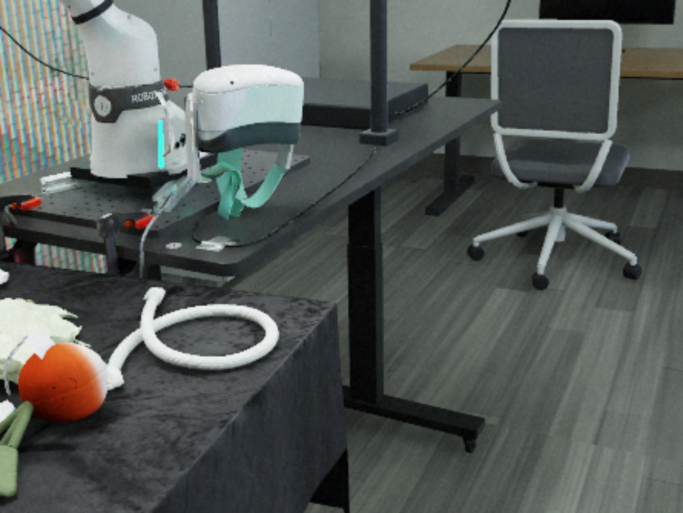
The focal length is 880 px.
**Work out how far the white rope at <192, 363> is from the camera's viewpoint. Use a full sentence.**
The range from the camera to the white rope at <192, 363> is 89 centimeters.

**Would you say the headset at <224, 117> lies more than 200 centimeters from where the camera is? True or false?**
False

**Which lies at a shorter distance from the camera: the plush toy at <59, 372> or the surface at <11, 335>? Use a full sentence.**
Of the plush toy at <59, 372> and the surface at <11, 335>, the shallower in depth is the plush toy at <59, 372>.

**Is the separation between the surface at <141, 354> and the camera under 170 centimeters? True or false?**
True

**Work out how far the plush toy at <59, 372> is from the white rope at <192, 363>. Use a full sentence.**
The distance from the plush toy at <59, 372> to the white rope at <192, 363> is 16 centimeters.

